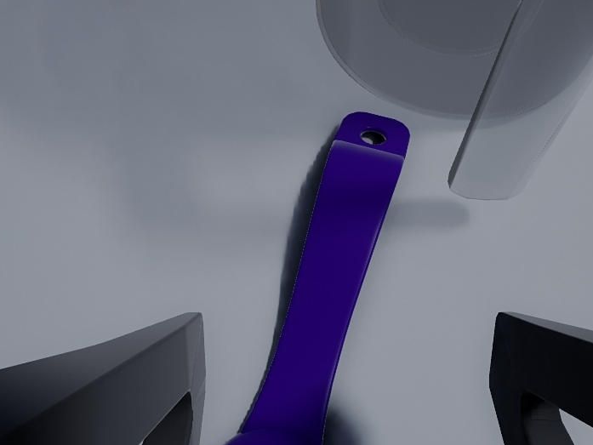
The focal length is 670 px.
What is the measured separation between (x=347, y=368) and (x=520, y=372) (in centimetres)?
5.4

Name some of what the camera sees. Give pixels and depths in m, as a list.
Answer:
- purple measuring spoon [293, 421]: 0.138 m

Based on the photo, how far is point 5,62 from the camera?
0.186 metres

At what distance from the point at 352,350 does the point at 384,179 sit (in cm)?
4.1

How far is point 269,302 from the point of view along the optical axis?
0.153 m

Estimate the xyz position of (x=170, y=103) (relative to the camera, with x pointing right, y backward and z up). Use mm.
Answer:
(-34, -180, 32)

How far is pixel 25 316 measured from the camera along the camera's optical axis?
0.151 meters

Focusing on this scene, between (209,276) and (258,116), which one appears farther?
(258,116)

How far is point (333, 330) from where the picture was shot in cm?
14.6

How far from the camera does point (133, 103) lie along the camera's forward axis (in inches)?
7.08

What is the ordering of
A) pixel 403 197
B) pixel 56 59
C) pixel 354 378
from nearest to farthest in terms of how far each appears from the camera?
1. pixel 354 378
2. pixel 403 197
3. pixel 56 59

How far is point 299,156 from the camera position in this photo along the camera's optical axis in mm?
172

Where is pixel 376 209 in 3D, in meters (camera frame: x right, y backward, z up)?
(0.018, -0.154, 0.003)

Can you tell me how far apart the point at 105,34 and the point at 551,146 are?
0.128 metres

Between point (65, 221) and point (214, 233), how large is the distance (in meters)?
0.037

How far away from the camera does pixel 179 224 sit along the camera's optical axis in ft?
0.533

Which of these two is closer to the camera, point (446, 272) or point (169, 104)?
point (446, 272)

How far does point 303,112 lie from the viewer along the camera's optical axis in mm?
179
